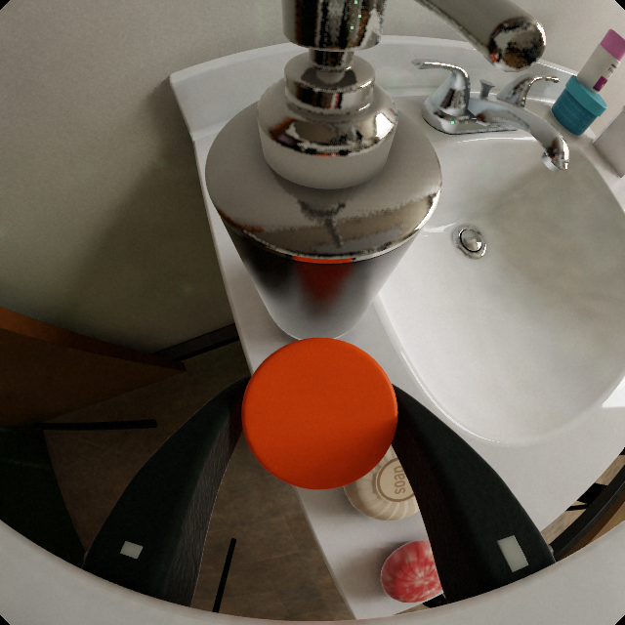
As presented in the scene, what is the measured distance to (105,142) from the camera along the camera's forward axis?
21.0 cm

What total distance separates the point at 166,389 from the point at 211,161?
1.139 m

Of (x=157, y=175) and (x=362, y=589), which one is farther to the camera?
(x=157, y=175)

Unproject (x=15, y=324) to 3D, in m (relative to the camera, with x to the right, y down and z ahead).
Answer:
(-0.469, 0.019, 0.306)

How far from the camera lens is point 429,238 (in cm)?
35.4

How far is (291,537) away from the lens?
0.889 metres

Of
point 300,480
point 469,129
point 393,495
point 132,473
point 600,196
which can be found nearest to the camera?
point 300,480

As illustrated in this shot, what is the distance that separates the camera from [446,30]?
0.643 feet

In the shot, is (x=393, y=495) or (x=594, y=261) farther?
(x=594, y=261)

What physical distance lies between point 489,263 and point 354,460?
0.367 meters

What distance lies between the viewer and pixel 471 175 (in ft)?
1.010

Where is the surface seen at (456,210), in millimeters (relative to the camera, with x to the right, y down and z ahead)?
(195, -138, 359)

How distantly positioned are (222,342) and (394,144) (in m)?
1.061

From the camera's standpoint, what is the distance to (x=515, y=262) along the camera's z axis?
0.350 meters

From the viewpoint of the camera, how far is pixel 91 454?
3.077ft

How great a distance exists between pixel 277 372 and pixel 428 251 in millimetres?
305

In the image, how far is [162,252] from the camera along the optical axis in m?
0.430
